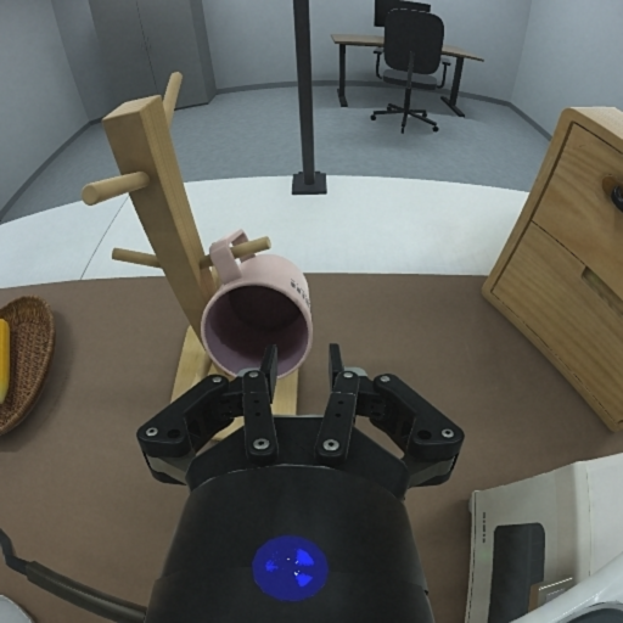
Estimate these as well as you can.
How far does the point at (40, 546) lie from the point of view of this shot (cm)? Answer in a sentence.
The distance between the lens and the point at (40, 546) is 24.2 cm.
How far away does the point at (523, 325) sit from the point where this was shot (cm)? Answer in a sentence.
The estimated depth of the point at (523, 325) from the camera is 42.6 cm.
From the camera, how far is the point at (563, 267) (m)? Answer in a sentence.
Along the camera's viewing axis, the point at (563, 267) is 0.323 m out.
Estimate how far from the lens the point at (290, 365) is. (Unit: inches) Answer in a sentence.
From the lens, the point at (290, 365) is about 9.4 in away.
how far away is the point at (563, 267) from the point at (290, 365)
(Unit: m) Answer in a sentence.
The straight-line distance between the point at (290, 365) and the point at (563, 267) is 0.364 m.
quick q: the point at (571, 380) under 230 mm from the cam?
Nope
